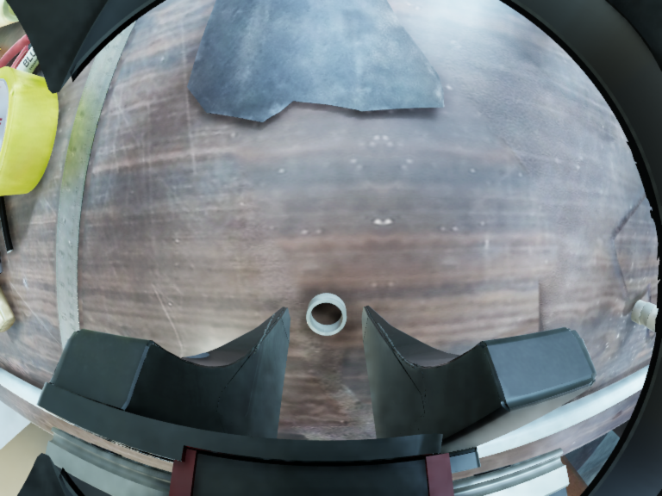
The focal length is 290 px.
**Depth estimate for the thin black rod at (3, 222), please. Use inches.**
5.7 in

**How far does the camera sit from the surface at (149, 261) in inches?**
6.1 in

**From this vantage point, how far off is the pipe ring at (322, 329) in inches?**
6.0 in

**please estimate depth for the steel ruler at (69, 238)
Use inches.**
5.9 in

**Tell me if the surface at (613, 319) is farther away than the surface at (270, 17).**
Yes

